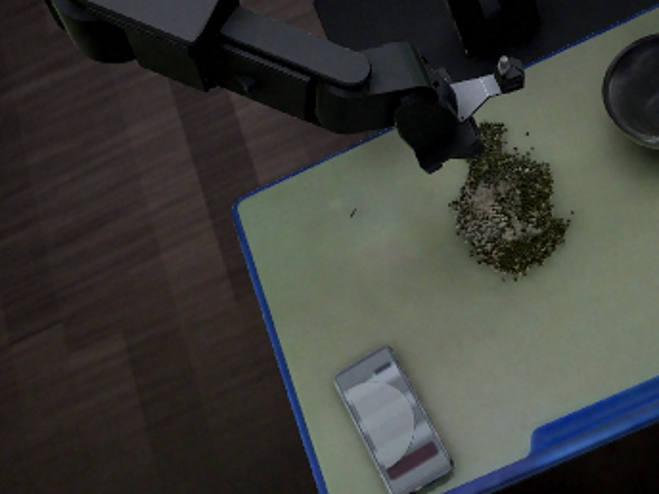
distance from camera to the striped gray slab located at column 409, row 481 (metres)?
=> ~1.16 m
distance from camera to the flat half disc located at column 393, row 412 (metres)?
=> ~1.20 m
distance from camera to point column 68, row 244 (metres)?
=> ~2.44 m
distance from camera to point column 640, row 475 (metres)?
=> ~1.86 m
